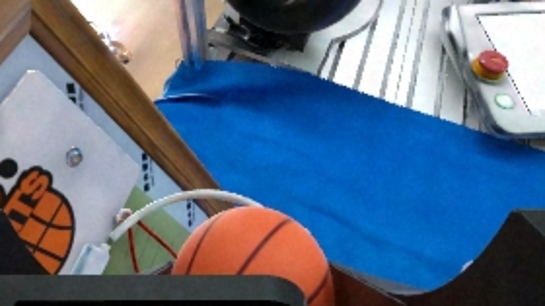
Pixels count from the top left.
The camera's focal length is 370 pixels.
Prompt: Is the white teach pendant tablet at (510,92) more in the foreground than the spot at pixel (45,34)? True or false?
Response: False

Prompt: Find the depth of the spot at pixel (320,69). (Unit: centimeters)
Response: About 57 cm.

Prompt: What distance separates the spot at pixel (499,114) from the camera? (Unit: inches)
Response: Approximately 20 in.

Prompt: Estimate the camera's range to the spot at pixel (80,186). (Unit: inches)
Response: Estimated at 8 in.

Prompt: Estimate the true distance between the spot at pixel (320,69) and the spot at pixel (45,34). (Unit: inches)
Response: 17 in or so.

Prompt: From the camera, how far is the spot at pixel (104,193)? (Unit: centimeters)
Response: It's roughly 23 cm from the lens.

